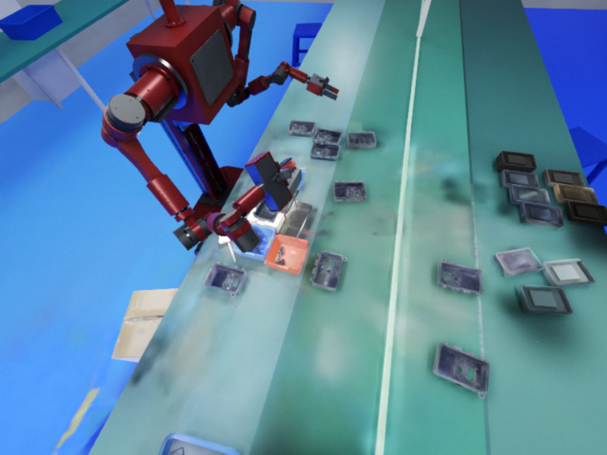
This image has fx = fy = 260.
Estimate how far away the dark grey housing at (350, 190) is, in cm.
116.2
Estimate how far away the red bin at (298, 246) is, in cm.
100.3
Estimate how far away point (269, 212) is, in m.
1.093
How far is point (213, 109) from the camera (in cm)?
100.5
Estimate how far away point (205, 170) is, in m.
1.518
